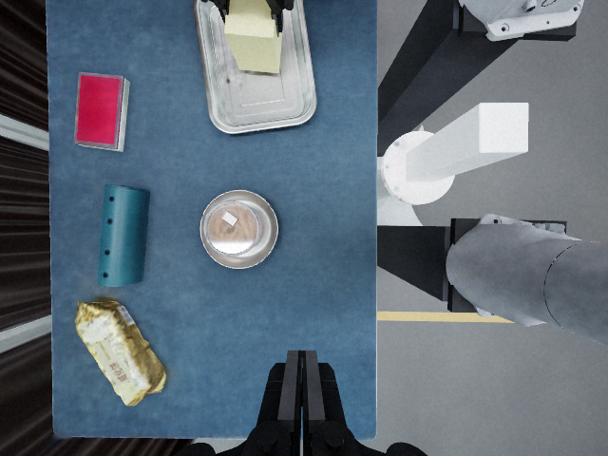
Q1. Given the yellow cube at pixel 246,22 and point 481,29, return the one farther from the camera.
A1. point 481,29

Q2. depth of the teal half-cylinder at pixel 119,269
Round it. Write numbers in words.
A2. thirty-four centimetres

Q3. I want to know how far point 286,262 is from the camera. Round it. Write numbers in words.
A3. thirty-eight centimetres

Q4. Please tell me the depth of the yellow snack package at pixel 139,363 as seen from the camera. Round it. Write numbers in words.
A4. thirty-five centimetres

Q5. Find the distance between the red flat box at pixel 95,88 and the camera. Round it. Write numbers in words.
A5. thirty-five centimetres

Q6. Give the 3D distance separating the yellow snack package at pixel 139,363 and the teal half-cylinder at pixel 119,269. Round it. Write numbers in words.
A6. sixteen centimetres

Q7. From where this photo was taken, how far away is point 492,9? Round it. Write numbers in words.
A7. thirty-five centimetres

Q8. distance point 286,262 and the red flat box at pixel 95,88
Round it. Write numbers in words.
A8. forty-four centimetres

